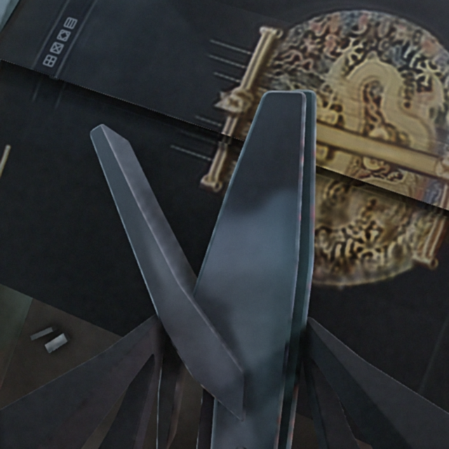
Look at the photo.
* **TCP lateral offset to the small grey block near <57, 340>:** Left 177 millimeters
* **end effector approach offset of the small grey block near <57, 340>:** 122 millimeters
